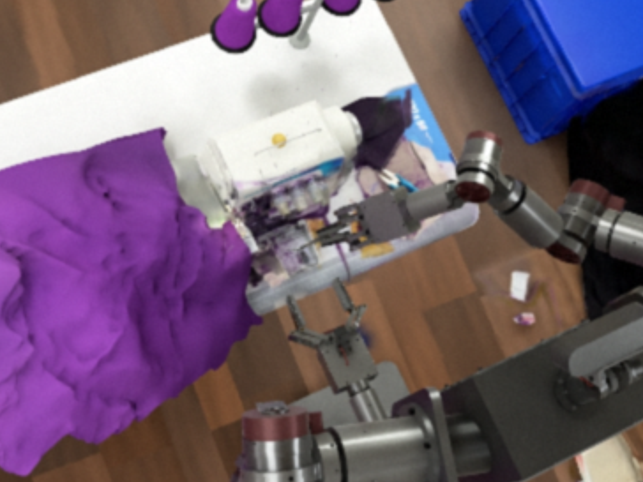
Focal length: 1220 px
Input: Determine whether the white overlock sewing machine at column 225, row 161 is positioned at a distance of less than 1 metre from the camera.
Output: No.
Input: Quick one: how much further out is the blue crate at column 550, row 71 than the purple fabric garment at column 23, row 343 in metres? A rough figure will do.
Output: Approximately 1.1 metres.
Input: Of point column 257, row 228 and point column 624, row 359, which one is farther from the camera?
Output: Point column 257, row 228.
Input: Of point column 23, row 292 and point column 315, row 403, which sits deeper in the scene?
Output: Point column 315, row 403.
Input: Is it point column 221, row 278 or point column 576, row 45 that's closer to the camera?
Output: Point column 221, row 278.
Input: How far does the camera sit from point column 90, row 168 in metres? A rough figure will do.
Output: Approximately 2.2 metres.
